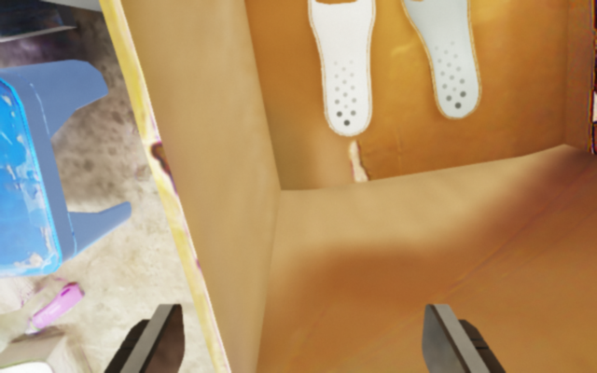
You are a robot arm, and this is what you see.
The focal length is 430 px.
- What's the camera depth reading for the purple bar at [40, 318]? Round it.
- 80 centimetres
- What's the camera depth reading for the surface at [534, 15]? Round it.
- 55 centimetres
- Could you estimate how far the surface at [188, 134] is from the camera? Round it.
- 22 centimetres
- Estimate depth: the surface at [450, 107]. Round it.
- 55 centimetres
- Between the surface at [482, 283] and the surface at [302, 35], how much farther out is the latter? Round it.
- 23 centimetres
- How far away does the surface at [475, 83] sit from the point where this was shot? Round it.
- 54 centimetres
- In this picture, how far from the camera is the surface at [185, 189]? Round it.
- 20 centimetres
